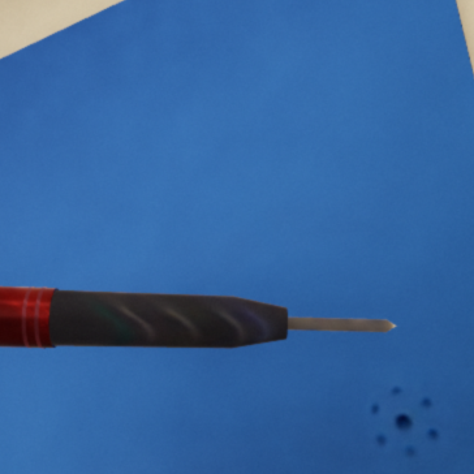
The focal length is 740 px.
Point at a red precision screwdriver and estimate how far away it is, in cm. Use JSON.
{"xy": [98, 319], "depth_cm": 14.6}
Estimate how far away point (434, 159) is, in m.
0.201
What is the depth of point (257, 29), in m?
0.231
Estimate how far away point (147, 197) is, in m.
0.245
